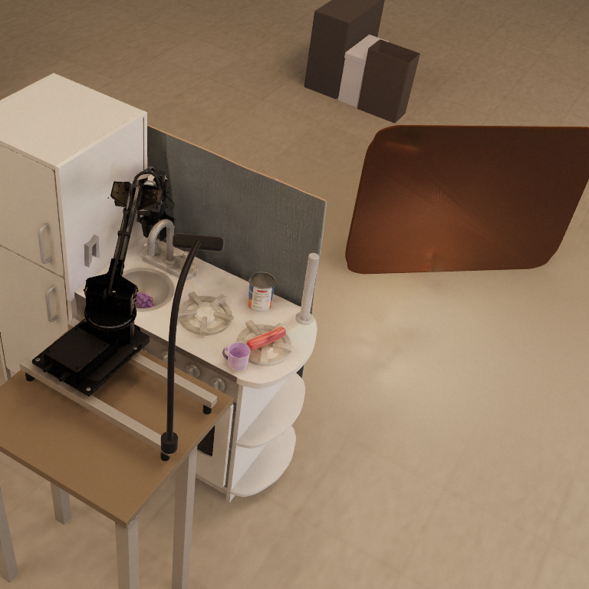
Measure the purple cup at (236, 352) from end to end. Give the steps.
Actual span ≈ 6.5 cm
Endpoints: (232, 343), (244, 368)
Apparent span = √((244 - 232)² + (368 - 343)²) = 28 px
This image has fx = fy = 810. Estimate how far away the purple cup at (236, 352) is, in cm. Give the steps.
Depth = focal length × actual span / apparent span = 810 × 6.5 / 28 = 188.0 cm
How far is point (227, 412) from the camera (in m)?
1.942
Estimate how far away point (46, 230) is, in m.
1.893
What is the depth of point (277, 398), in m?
2.133
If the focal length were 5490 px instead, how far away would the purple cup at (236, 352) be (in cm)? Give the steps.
Depth = focal length × actual span / apparent span = 5490 × 6.5 / 28 = 1274.5 cm
